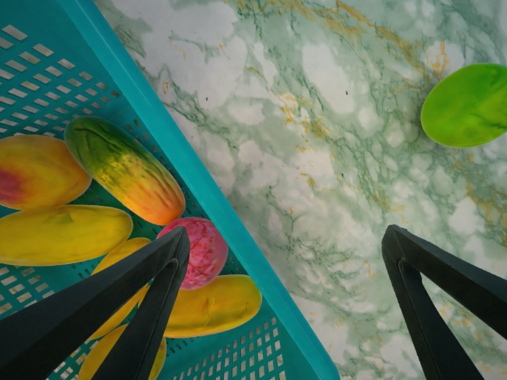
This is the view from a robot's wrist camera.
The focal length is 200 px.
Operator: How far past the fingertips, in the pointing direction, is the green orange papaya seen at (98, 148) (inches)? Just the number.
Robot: 3.5
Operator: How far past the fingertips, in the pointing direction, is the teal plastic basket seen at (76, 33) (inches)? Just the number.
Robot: 3.9
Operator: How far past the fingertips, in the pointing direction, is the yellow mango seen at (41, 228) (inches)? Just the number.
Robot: 2.3
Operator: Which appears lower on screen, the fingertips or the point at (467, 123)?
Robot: the fingertips
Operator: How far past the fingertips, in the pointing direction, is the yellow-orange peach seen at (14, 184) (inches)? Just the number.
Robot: 2.5
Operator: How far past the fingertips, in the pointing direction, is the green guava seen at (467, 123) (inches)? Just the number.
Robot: 4.4
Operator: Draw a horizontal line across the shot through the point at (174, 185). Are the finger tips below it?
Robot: yes
